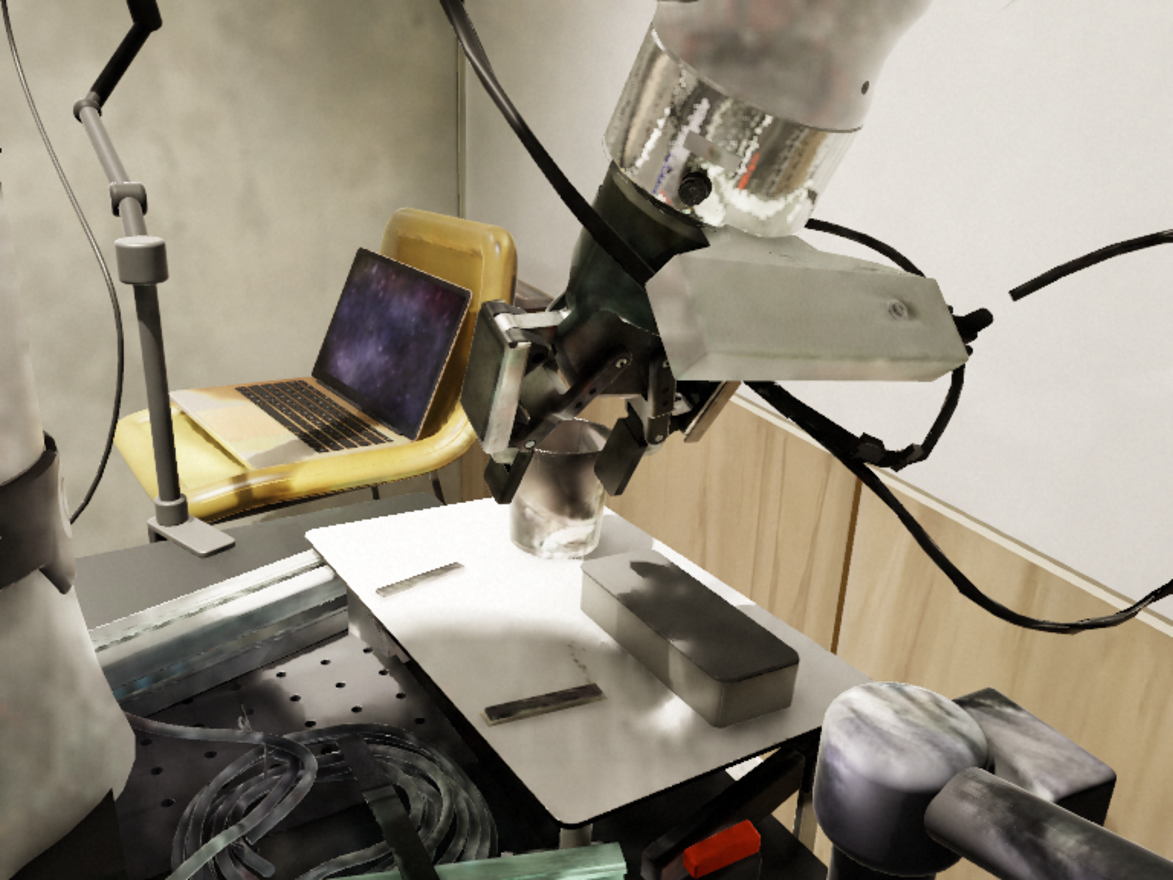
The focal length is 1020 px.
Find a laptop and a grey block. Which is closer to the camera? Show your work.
Laptop: pixel (371, 336), depth ≈ 141.0 cm
Grey block: pixel (710, 631), depth ≈ 49.7 cm
Compare the depths: 49.7 < 141.0
Closer to the camera: grey block
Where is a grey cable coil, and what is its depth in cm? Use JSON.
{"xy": [211, 825], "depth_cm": 44.6}
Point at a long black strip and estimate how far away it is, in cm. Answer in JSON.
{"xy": [356, 747], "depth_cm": 47.9}
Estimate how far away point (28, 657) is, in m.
0.36
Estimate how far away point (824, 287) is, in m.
0.36
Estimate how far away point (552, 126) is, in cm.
132.0
